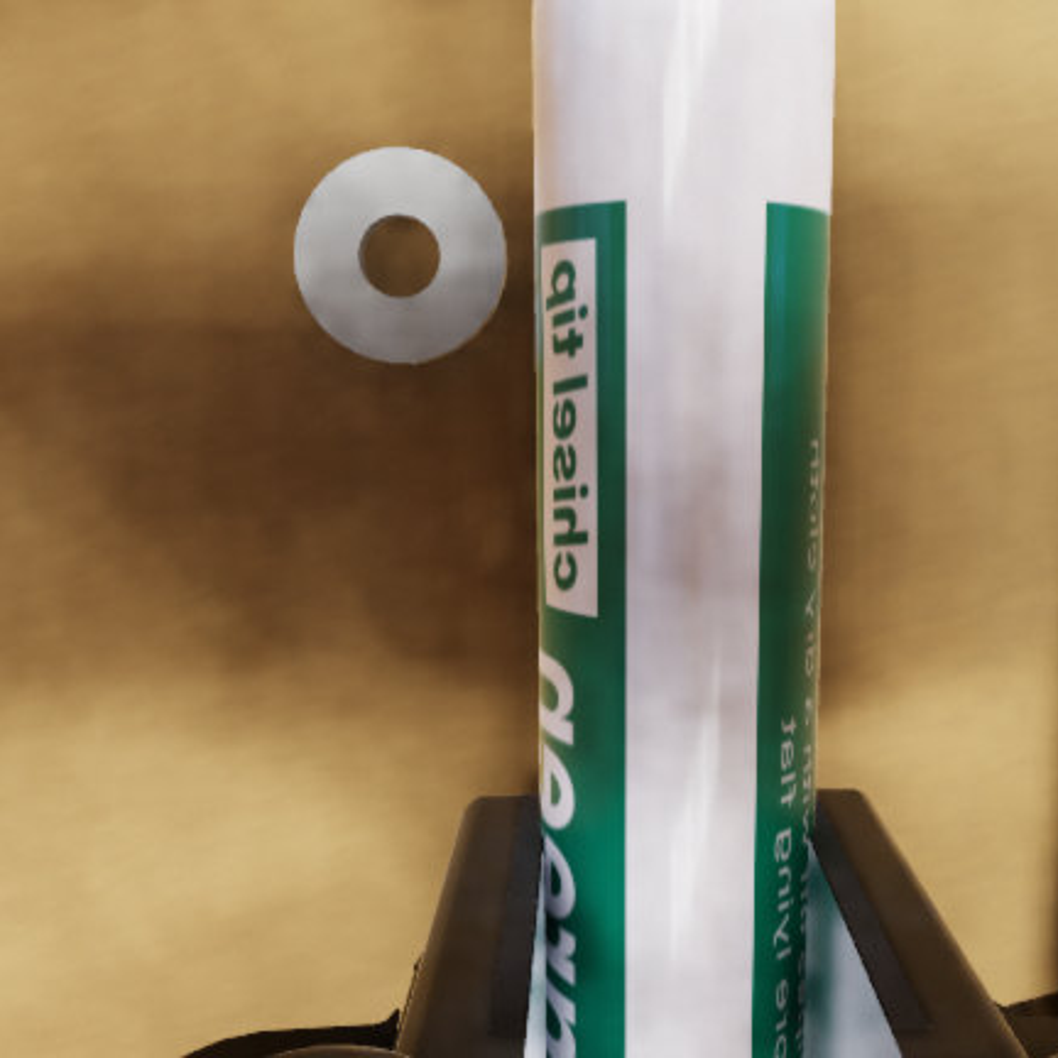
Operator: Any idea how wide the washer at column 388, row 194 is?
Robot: 0.018 m
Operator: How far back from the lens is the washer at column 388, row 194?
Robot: 0.096 m
